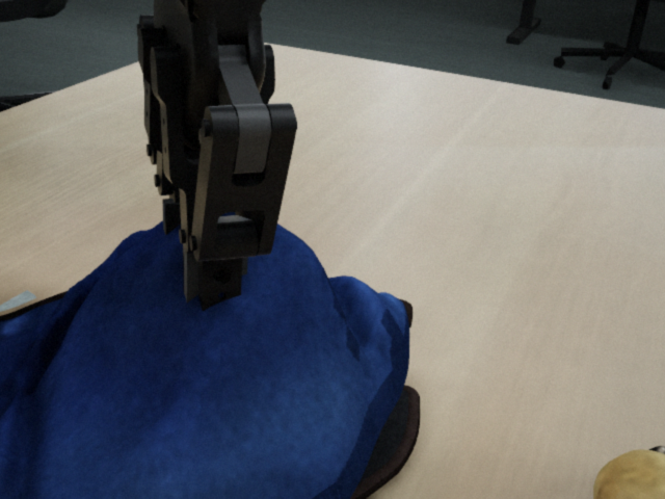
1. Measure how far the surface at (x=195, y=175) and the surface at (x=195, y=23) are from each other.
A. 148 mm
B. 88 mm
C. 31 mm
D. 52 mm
D
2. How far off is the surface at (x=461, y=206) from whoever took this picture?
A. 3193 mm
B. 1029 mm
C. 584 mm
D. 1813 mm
C
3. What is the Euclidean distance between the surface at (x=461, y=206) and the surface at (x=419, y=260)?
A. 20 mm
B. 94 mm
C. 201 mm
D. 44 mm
B
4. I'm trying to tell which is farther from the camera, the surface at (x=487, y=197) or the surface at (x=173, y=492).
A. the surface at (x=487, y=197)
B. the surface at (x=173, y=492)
A
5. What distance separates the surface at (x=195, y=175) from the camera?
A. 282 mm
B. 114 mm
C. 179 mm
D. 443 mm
A
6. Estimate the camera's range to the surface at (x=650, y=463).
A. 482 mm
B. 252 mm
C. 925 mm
B
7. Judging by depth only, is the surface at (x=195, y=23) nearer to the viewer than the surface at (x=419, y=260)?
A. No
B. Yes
B
